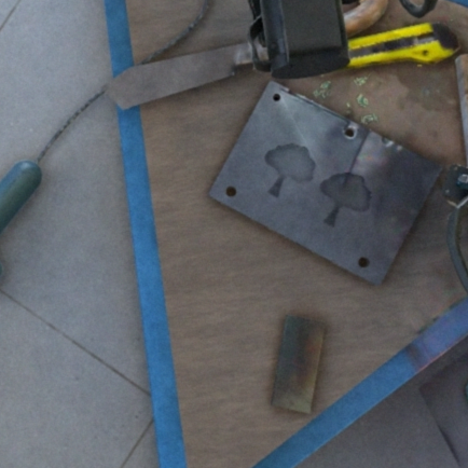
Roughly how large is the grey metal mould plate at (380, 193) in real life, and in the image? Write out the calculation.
True span ~ 20.0 cm
Opposite edges: (239, 136), (410, 227)
Span in pixels = sqrt((410 - 239)**2 + (227 - 136)**2) = 194 px
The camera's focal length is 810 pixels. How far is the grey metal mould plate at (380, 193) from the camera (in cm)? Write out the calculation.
Depth = focal length * true span / span in pixels = 810 * 20.0 / 194 = 83.5 cm
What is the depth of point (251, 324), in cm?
85.7
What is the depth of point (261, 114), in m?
0.857
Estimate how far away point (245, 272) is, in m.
0.862
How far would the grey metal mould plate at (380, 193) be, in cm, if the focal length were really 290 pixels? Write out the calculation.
Depth = focal length * true span / span in pixels = 290 * 20.0 / 194 = 29.9 cm
